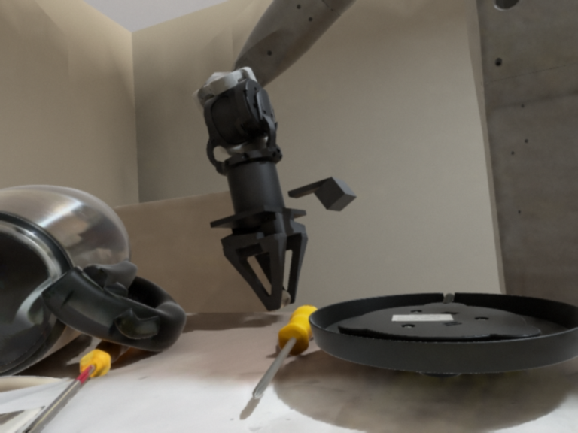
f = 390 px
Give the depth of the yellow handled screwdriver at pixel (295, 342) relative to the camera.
27.0 centimetres
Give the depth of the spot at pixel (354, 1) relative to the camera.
72.9 centimetres
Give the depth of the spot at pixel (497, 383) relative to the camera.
20.0 centimetres
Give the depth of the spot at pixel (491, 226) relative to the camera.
205.1 centimetres
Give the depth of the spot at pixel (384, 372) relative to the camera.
22.8 centimetres
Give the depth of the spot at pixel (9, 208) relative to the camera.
26.3 centimetres
